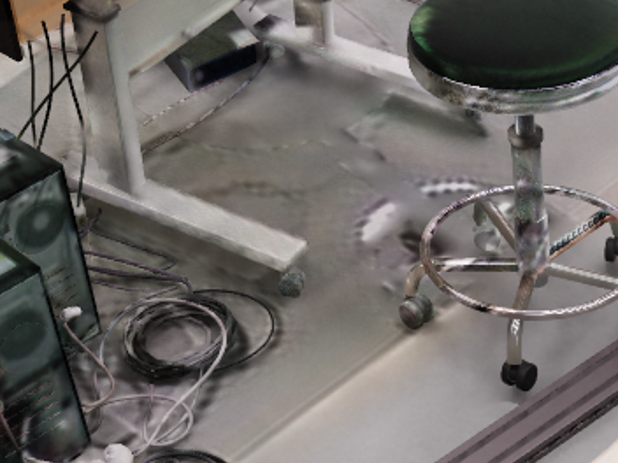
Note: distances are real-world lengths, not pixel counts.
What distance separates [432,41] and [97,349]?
76.1 cm

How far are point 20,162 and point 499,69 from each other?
2.472ft

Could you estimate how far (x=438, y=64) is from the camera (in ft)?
7.114

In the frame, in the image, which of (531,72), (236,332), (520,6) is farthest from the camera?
(236,332)

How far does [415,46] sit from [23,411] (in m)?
0.758

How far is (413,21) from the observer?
7.425 ft

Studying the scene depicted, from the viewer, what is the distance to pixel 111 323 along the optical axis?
256.9 centimetres

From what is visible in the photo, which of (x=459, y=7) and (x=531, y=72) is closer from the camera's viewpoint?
(x=531, y=72)

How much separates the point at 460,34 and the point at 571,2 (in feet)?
0.578

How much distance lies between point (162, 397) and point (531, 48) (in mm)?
783

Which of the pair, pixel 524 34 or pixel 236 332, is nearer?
pixel 524 34

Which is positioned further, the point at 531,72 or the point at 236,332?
the point at 236,332

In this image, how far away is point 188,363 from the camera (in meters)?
2.448

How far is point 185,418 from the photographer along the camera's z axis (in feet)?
7.789

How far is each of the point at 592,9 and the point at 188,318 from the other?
83.2 centimetres

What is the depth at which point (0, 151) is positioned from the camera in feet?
7.887

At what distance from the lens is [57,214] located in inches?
94.27

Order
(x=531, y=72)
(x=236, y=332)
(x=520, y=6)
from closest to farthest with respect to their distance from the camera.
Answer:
(x=531, y=72) < (x=520, y=6) < (x=236, y=332)

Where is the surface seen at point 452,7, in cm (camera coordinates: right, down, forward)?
(20.8, -32.6, 226.7)

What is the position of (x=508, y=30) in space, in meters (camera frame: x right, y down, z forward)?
(0.280, -0.283, 2.189)

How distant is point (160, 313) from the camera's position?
2552 mm

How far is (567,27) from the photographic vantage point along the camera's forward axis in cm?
217.9

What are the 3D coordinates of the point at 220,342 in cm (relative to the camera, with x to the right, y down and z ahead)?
(-14.0, 17.7, 247.6)
